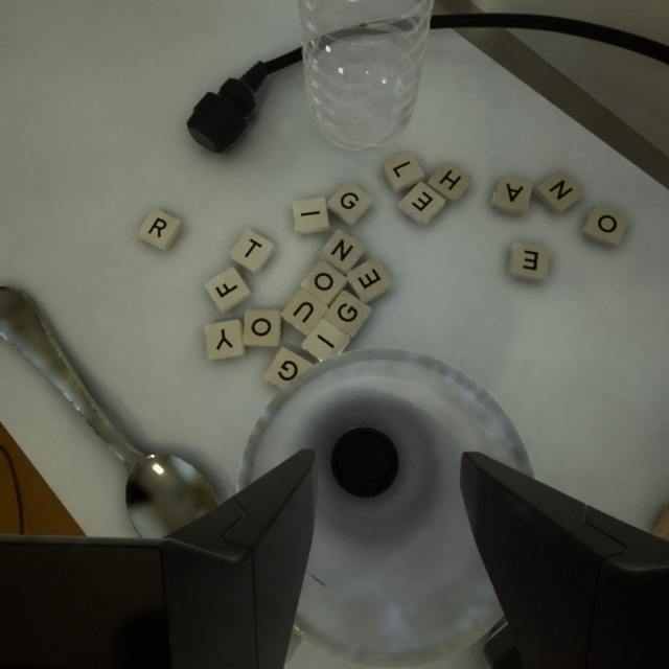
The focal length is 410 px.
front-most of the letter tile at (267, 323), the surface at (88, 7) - The letter tile at (267, 323)
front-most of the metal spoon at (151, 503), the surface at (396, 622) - The surface at (396, 622)
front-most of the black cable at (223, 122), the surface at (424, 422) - The surface at (424, 422)
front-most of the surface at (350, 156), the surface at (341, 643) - The surface at (341, 643)
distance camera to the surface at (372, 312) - 8.9 inches
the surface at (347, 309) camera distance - 8.7 inches
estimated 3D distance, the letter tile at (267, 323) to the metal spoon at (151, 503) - 4.2 inches
